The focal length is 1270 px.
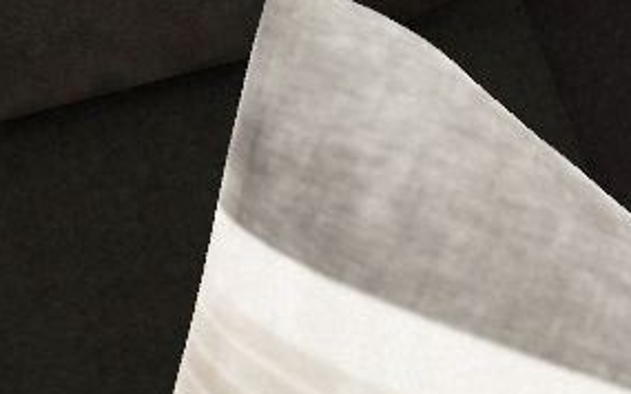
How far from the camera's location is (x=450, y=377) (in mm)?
158

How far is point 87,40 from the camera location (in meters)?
0.423

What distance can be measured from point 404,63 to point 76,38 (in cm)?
27.6

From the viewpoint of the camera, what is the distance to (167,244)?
0.477 m

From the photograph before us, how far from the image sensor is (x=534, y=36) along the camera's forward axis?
2.003 feet

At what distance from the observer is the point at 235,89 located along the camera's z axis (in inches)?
20.26

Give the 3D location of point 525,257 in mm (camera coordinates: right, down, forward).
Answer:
(26, 8, 156)

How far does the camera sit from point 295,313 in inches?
6.41

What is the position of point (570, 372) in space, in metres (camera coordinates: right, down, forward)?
(0.032, 0.022, 0.157)

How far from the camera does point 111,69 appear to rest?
455mm

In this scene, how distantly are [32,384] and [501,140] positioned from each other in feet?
1.015

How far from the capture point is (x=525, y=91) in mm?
593

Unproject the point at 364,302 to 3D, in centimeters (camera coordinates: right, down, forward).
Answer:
(0.6, 1.3, 15.8)

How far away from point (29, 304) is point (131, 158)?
6.9 cm

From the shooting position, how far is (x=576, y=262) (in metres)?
0.158
